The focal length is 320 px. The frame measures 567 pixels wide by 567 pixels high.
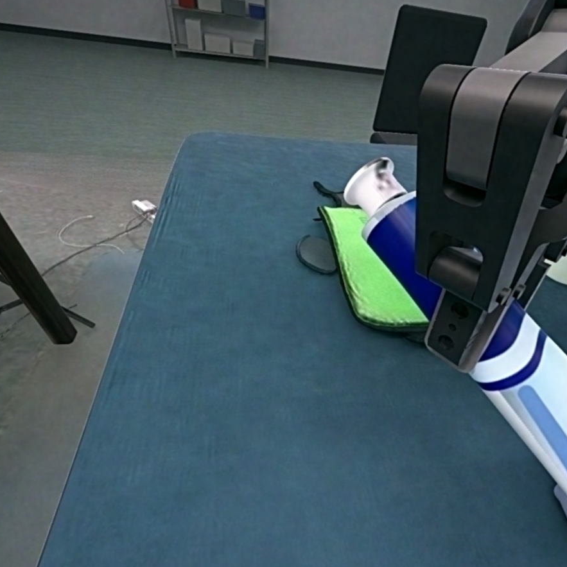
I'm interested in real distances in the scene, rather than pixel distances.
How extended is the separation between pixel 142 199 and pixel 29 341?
3.080 ft

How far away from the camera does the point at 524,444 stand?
8.83 inches

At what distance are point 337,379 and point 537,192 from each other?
22.5cm

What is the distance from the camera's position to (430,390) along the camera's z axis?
256mm

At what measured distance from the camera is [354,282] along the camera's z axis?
327mm

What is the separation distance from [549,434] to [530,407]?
10mm

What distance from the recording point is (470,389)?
0.256 meters

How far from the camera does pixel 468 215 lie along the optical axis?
6.7cm

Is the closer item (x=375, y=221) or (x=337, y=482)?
(x=375, y=221)

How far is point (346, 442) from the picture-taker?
226 millimetres

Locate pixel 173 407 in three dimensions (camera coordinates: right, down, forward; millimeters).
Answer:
(-76, 88, 243)

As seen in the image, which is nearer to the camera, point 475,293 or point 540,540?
point 475,293

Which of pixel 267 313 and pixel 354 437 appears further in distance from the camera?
pixel 267 313

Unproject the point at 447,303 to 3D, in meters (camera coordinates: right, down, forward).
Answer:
(0.060, 0.007, 0.110)

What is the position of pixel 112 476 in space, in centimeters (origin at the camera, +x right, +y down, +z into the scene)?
(-10.1, 11.7, 21.2)

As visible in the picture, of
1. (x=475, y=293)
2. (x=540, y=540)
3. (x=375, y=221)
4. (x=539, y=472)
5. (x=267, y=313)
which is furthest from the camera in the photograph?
(x=267, y=313)

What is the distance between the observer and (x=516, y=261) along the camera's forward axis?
0.075 meters

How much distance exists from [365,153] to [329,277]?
386mm

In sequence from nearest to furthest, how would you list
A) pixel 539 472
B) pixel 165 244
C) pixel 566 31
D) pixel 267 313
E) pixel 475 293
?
pixel 566 31 → pixel 475 293 → pixel 539 472 → pixel 267 313 → pixel 165 244

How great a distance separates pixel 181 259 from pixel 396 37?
4.738 feet

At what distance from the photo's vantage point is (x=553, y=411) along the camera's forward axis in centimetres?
10.5

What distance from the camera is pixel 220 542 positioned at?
187mm

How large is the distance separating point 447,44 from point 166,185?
4.778 feet
